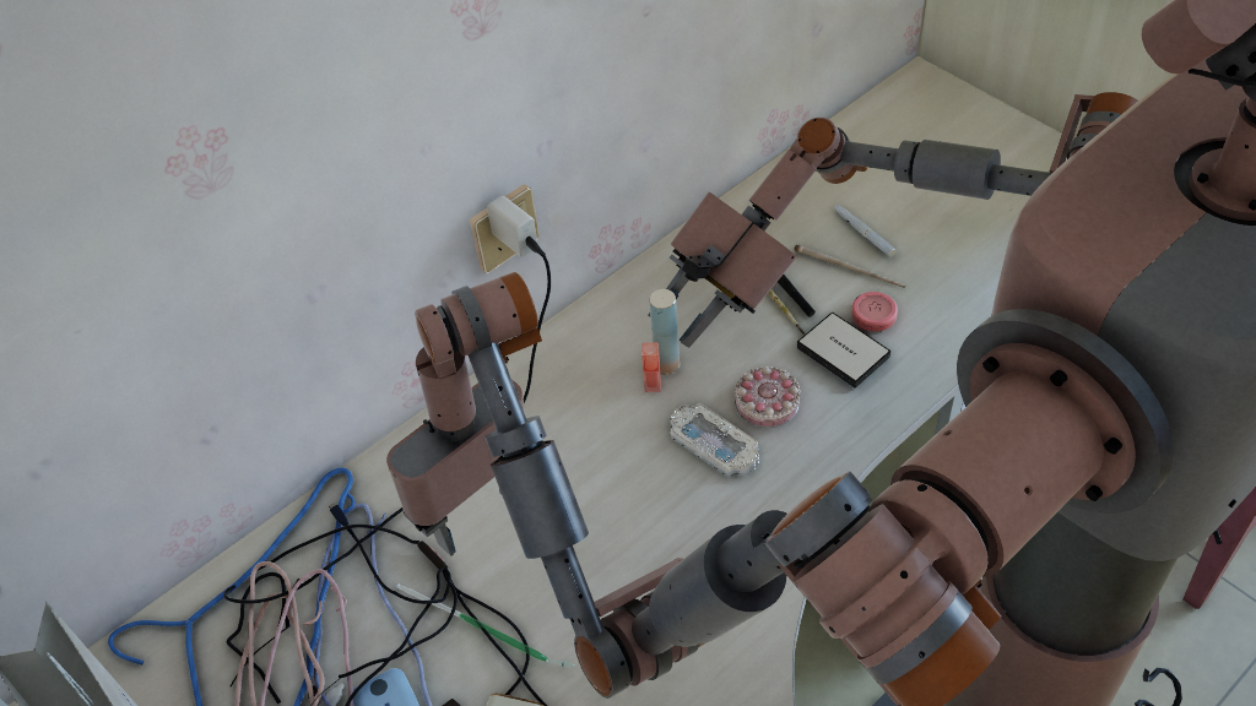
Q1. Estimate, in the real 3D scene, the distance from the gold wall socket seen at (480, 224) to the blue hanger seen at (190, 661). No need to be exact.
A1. I'd say 0.6 meters.

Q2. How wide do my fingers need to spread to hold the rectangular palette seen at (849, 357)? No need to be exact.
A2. That'd be about 0.1 meters.

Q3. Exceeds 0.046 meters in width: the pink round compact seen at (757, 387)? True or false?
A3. true

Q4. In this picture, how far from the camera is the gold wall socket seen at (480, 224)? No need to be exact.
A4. That's 1.5 meters.

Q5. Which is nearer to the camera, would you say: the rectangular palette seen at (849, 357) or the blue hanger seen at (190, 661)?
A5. The blue hanger is in front.

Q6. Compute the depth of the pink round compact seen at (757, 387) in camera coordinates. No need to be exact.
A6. The camera is 1.6 meters from the pink round compact seen at (757, 387).

